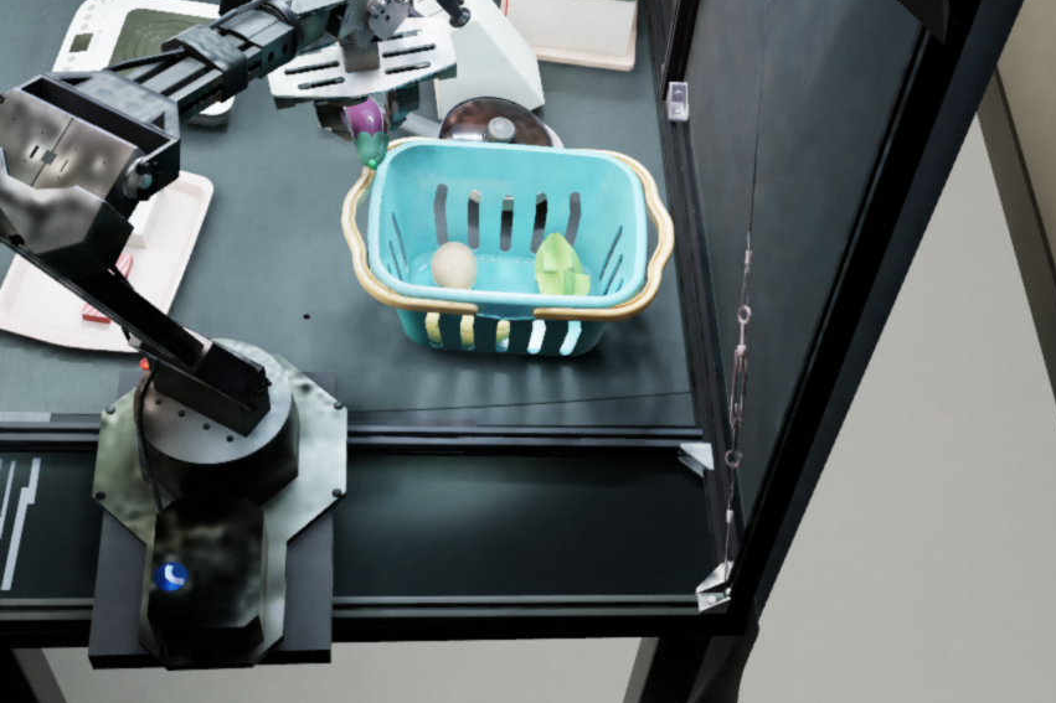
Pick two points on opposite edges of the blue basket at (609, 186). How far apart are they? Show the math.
Physical size ≈ 28.4 cm
Edges: (345, 236), (668, 260)
Size in pixels = sqrt((668 - 345)^2 + (260 - 236)^2) = 324 px
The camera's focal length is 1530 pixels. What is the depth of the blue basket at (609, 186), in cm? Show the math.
Depth = focal length * physical size / size in pixels = 1530 * 28.4 / 324 = 134.1 cm
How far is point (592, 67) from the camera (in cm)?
165.3
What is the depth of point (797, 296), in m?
1.14
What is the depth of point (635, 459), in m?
1.39
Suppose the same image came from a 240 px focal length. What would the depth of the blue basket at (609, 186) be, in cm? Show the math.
Depth = focal length * physical size / size in pixels = 240 * 28.4 / 324 = 21.0 cm
